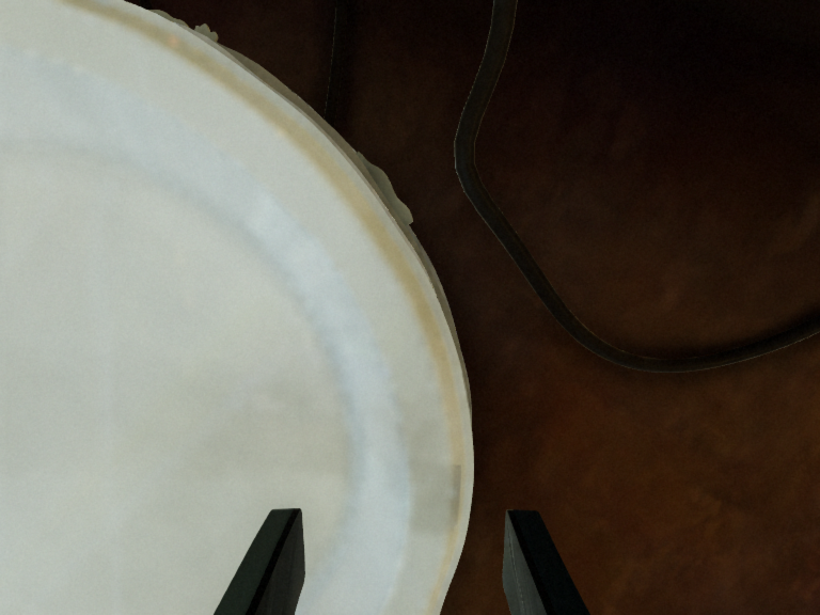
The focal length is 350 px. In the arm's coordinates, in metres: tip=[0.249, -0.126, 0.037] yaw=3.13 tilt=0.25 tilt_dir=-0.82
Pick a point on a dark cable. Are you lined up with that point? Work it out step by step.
Dark cable: pixel (781, 341)
Where the gripper would land: (412, 509)
Gap right in the picture ≈ 0.115 m
Gap up in the picture ≈ 0.045 m
Picture right, in the arm's axes = (cos(yaw), sin(yaw)) = (cos(3.13), sin(3.13)) = (-1.000, 0.012)
Picture up, in the arm's axes = (-sin(yaw), cos(yaw)) = (-0.012, -1.000)
Move = gap right × picture right + gap up × picture up = 0.115 × (-1.000, 0.012) + 0.045 × (-0.012, -1.000) = (-0.116, -0.044) m
New position = tip + move = (0.249, -0.126) + (-0.116, -0.044) = (0.133, -0.170) m
Length of the move = √((-0.116)² + (-0.044)²) = 0.124 m
Lined up (within 0.02 m)? 0.124 ≥ 0.02, so no
